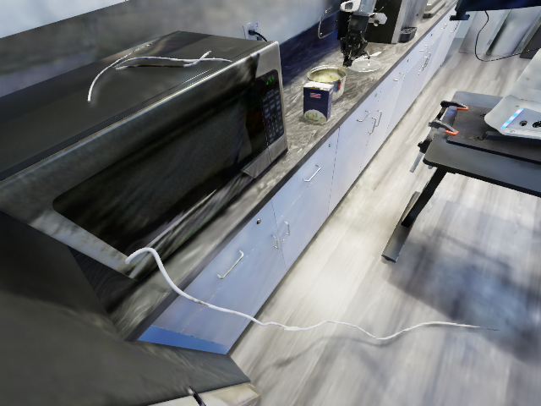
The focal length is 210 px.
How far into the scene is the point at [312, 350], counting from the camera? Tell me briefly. The depth is 1117 mm.
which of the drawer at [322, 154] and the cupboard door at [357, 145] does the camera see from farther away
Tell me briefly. The cupboard door is the farther one.
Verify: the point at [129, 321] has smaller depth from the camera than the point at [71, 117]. no
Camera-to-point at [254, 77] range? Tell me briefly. Approximately 520 mm.
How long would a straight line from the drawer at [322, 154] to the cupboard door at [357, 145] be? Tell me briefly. About 517 mm.
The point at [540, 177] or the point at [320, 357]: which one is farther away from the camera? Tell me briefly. The point at [320, 357] is the more distant one.
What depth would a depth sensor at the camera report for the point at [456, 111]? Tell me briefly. Roughly 948 mm.
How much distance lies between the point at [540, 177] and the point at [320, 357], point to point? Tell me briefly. Around 1154 mm, point to point.
